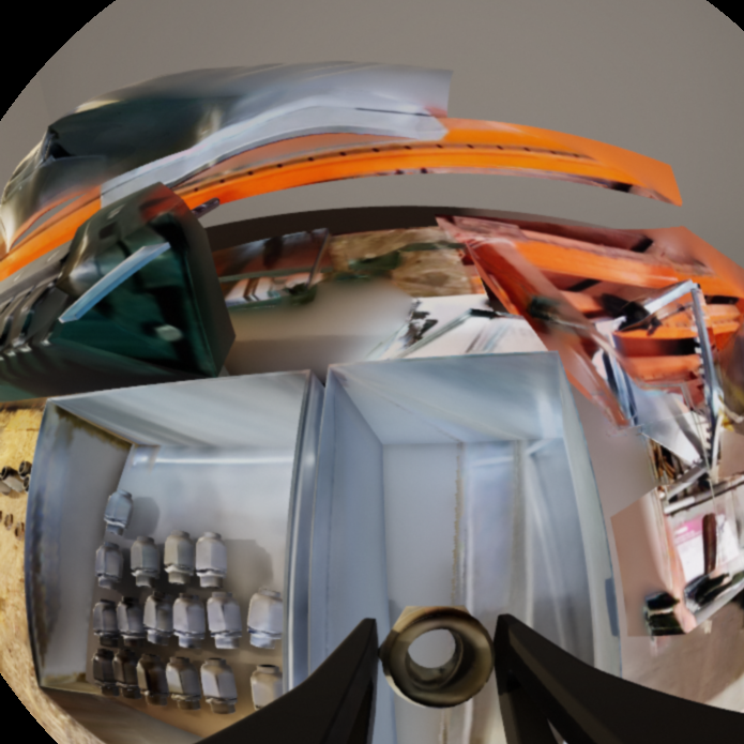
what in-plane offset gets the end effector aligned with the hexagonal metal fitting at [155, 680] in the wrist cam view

Left: 202 millimeters, down: 164 millimeters.

